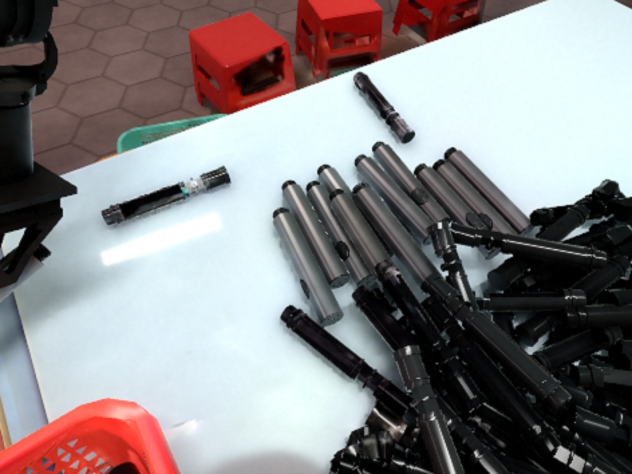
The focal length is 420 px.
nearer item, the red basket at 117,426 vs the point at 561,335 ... the red basket at 117,426
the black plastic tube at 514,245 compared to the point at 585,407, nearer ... the point at 585,407
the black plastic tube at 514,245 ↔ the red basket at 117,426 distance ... 38.4 centimeters
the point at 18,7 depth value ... 25.7 centimeters
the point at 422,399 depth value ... 32.9 centimeters
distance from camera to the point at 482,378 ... 34.2 centimeters
